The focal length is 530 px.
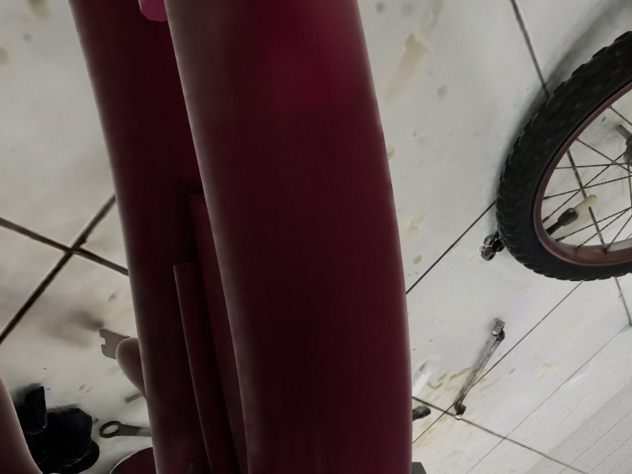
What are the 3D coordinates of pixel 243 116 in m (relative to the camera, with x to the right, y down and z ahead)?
(-0.011, -0.019, 0.083)

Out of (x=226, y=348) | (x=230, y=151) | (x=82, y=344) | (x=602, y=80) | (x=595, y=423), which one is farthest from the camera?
(x=595, y=423)

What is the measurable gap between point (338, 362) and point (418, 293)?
25.13 inches

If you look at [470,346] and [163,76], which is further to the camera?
[470,346]

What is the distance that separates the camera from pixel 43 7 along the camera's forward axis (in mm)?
307

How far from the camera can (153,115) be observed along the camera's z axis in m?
0.140

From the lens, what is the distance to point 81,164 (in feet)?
1.216

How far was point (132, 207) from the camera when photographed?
140mm

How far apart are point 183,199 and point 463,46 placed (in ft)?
1.416

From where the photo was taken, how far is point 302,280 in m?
0.085

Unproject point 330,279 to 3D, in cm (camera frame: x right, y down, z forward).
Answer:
(0.2, 0.7, 8.5)

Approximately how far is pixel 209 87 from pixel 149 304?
7.5 cm

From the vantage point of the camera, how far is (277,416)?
0.305 feet

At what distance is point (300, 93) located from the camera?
8.2cm

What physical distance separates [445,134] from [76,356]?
0.421 metres

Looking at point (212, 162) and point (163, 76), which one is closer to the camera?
point (212, 162)

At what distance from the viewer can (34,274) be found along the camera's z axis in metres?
0.398
